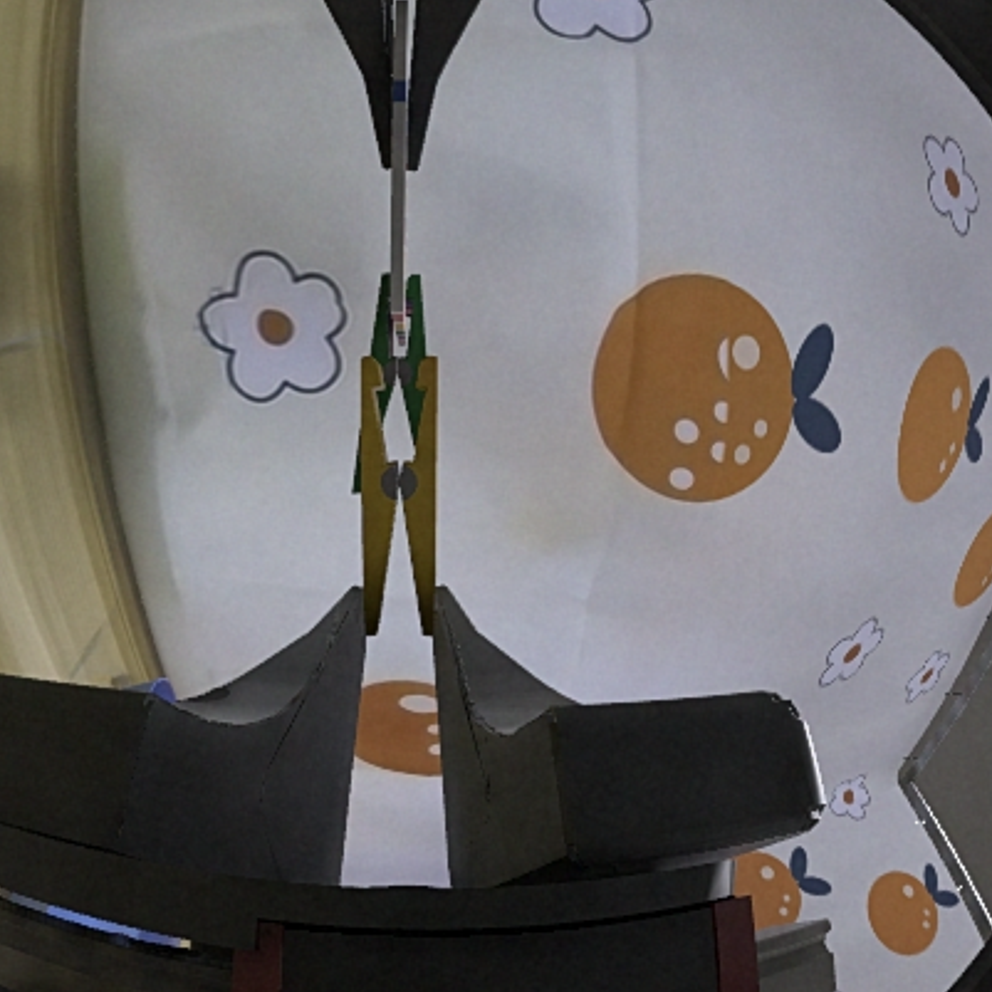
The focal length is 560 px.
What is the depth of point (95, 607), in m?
0.353
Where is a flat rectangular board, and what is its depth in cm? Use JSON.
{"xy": [397, 265], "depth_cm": 10.6}
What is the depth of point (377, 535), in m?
0.140
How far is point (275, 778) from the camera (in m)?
0.064
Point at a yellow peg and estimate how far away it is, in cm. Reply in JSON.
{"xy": [416, 508], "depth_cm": 13.8}
